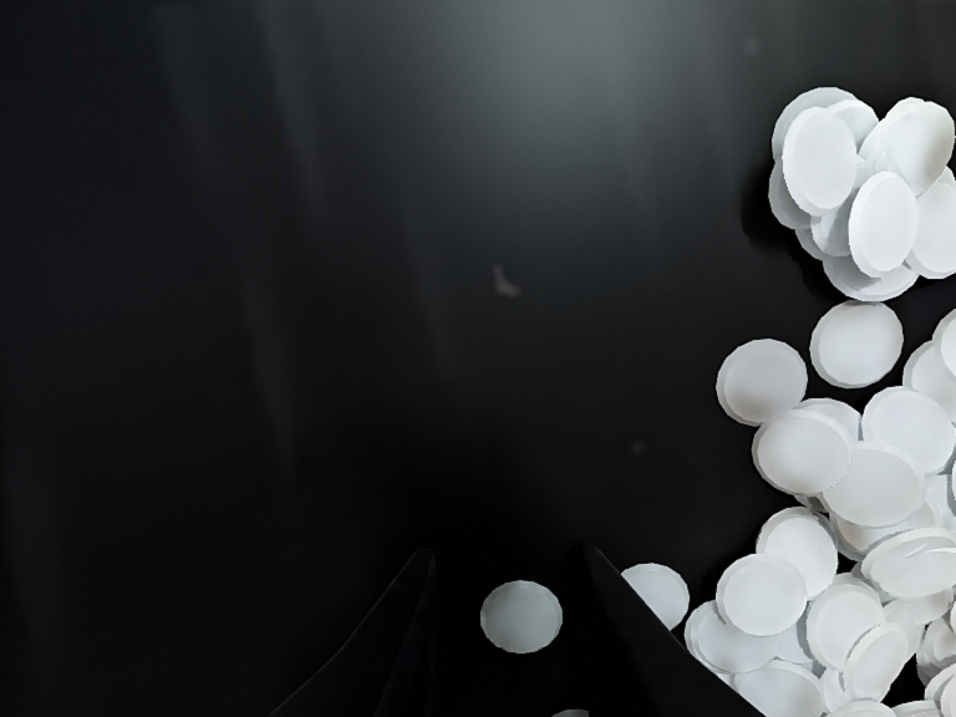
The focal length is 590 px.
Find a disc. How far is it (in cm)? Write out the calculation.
Position in the image: (758, 603)
Edges: (716, 595), (807, 595)
Span in the image = 807 − 716 = 91 px
True span ≈ 1.6 cm
Distance = focal length × true span / span in the image = 590 × 1.6 / 91 = 10.4 cm
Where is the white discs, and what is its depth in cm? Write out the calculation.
Position in the image: (881, 230)
Edges: (862, 102), (862, 301)
Span in the image = 301 − 102 = 199 px
True span ≈ 3.1 cm
Distance = focal length × true span / span in the image = 590 × 3.1 / 199 = 9.2 cm
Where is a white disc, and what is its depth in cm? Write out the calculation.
Position in the image: (528, 610)
Edges: (480, 616), (562, 616)
Span in the image = 562 − 480 = 82 px
True span ≈ 1.6 cm
Distance = focal length × true span / span in the image = 590 × 1.6 / 82 = 11.5 cm
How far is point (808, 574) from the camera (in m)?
0.106
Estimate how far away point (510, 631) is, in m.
0.114
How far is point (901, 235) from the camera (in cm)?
9.1
